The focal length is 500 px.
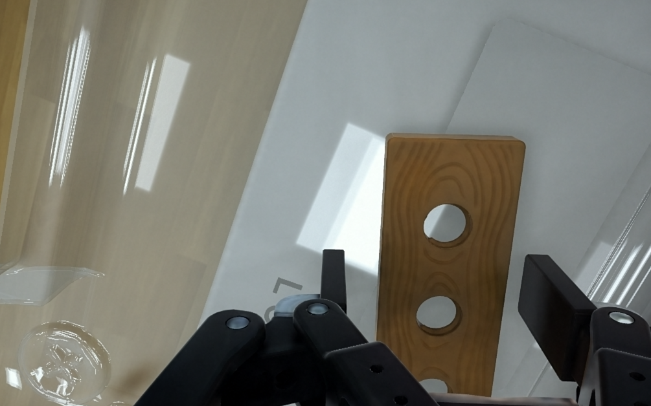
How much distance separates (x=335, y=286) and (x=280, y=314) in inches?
0.70

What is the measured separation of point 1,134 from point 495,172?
0.27m

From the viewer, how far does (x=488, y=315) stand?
0.518 feet

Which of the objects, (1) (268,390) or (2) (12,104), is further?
(2) (12,104)

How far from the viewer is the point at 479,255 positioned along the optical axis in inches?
5.98

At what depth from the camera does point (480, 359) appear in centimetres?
16.3

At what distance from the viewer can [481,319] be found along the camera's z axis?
0.520 feet

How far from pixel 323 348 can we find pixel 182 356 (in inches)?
1.13

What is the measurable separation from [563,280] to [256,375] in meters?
0.09

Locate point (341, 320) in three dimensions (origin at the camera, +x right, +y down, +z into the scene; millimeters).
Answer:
(4, 27, 115)

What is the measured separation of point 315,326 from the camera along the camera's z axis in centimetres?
11.2

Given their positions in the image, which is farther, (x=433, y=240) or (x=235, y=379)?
(x=433, y=240)

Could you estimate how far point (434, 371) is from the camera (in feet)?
0.54

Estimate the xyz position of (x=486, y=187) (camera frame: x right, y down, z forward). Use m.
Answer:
(0.047, -0.004, 0.146)

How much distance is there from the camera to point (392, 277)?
155 millimetres

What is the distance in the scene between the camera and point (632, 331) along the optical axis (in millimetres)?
111

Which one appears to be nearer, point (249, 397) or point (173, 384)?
point (173, 384)
